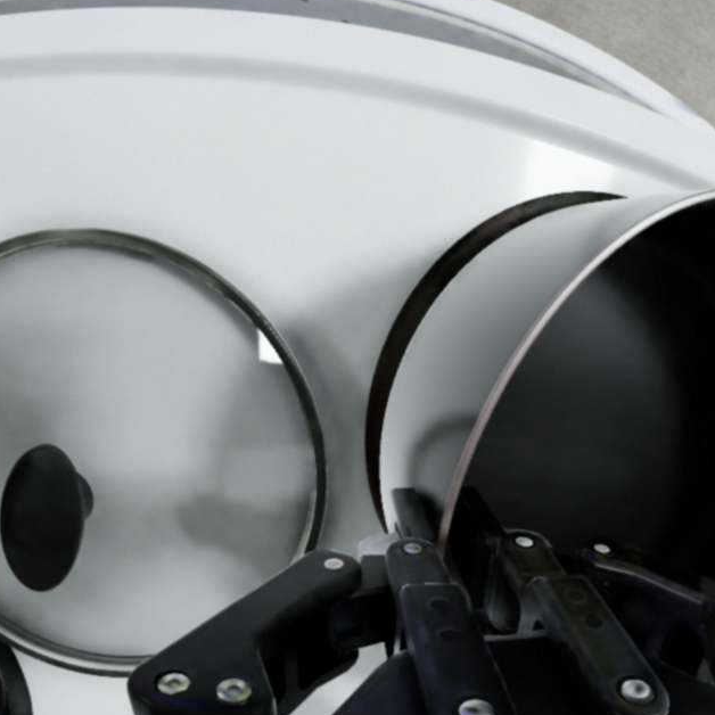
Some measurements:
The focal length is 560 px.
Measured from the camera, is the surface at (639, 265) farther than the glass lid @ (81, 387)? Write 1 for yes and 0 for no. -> 1
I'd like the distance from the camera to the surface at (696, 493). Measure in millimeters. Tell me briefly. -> Along the camera's viewing axis, the surface at (696, 493) is 272mm out.
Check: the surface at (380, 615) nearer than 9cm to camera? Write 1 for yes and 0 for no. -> 0
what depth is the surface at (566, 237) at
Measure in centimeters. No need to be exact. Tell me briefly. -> The surface at (566, 237) lies at roughly 16cm from the camera.
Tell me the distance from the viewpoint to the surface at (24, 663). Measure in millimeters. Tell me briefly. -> The estimated depth of the surface at (24, 663) from the camera is 253mm.
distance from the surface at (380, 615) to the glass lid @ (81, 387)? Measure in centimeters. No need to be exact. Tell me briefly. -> The straight-line distance between the surface at (380, 615) and the glass lid @ (81, 387) is 16cm.
